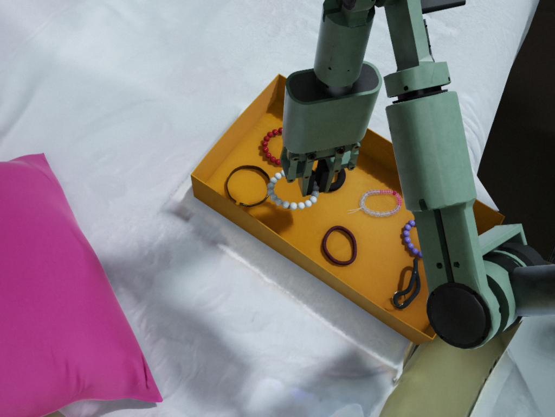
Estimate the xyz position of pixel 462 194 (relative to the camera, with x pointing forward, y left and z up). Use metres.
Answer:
(0.572, -0.155, 0.012)

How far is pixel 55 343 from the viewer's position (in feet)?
2.37

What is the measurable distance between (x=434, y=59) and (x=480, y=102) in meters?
0.10

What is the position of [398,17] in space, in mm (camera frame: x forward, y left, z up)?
(581, -103, 163)

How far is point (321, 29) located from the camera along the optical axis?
621mm

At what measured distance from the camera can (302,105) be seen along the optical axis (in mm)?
679

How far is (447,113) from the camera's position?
56.6 centimetres

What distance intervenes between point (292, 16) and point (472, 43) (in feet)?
0.96

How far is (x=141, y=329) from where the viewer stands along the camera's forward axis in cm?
87.3

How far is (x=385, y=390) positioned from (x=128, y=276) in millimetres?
365

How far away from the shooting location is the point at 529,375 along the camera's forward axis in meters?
0.83

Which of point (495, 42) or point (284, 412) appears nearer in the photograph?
point (284, 412)

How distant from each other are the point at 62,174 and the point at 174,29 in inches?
11.98

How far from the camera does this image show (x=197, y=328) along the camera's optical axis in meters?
0.87

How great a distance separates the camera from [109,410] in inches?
32.35

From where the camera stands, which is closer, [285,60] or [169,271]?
[169,271]

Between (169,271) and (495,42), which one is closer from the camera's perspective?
(169,271)
